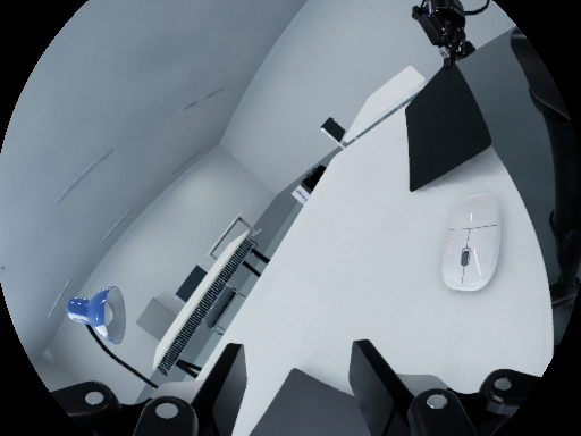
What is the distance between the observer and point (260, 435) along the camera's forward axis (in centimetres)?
13.4

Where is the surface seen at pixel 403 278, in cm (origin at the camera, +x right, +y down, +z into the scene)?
(12.7, 6.8, 19.9)

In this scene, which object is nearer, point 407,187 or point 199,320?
point 407,187

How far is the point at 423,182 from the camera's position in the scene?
260 millimetres

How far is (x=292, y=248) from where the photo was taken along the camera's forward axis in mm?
543

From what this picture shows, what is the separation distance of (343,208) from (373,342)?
1.090ft

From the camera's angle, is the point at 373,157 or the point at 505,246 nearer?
the point at 505,246

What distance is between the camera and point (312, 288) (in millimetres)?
331

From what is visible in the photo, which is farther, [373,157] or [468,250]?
[373,157]

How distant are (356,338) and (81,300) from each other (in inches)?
18.91

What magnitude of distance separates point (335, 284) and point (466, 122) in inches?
11.89

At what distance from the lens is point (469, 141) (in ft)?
0.568

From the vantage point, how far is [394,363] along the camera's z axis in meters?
0.133

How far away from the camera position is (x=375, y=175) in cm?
44.5

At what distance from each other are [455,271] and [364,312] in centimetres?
11.3

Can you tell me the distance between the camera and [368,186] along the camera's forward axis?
435mm

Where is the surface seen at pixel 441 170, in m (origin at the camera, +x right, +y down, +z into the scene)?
(0.208, -0.065, 0.223)

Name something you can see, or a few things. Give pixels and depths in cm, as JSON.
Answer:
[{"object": "blue desk lamp", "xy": [95, 308], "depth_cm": 21.4}, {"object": "white mouse", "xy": [478, 229], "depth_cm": 13.0}, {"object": "long cream slab", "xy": [241, 249], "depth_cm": 140.5}]
